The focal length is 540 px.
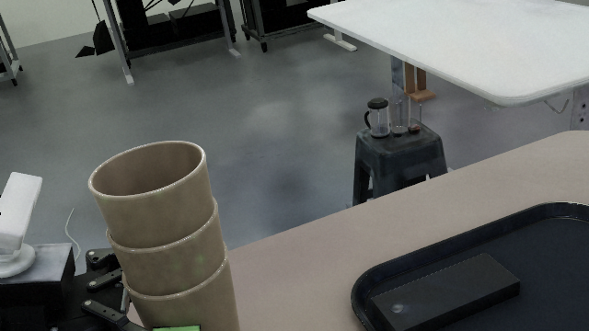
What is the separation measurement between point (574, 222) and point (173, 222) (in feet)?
1.743

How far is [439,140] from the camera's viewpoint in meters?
1.904

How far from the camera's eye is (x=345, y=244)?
2.368ft

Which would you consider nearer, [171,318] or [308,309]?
[171,318]

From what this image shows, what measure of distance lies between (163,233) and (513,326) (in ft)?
1.239

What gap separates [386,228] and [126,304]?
0.386 meters

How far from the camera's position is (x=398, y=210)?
0.772m

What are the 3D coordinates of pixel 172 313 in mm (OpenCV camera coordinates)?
(-95, 116, 421)

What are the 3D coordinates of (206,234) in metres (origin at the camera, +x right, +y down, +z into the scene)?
(-0.067, 0.053, 0.411)

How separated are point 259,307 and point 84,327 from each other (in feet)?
0.830

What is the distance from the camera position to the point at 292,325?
1.990 ft

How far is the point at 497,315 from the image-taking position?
0.570 m

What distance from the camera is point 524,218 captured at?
69.4 cm

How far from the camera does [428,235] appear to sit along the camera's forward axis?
0.711m

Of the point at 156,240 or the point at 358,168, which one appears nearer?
the point at 156,240

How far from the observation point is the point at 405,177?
190.2cm

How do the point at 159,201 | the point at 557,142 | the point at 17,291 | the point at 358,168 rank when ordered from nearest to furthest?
the point at 159,201 → the point at 17,291 → the point at 557,142 → the point at 358,168
